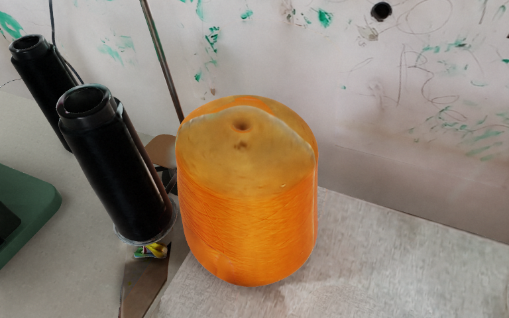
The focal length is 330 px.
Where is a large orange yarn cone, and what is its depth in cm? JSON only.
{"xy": [264, 200], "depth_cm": 26.0}
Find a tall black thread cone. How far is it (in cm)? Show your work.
Pixel: (138, 203)
Endpoints: (75, 86), (153, 238)
Size in the image = √((153 − 75)² + (238 − 86)²) = 171 px
Actual size ≈ 19.0 cm
Distance from the camera = focal length × actual size ÷ size in the image = 330 × 19.0 ÷ 171 = 36.7 cm
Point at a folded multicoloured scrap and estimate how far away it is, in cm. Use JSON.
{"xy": [149, 252], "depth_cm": 40.5}
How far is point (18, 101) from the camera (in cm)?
68.3
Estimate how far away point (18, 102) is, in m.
0.68
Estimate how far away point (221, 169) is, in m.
0.26
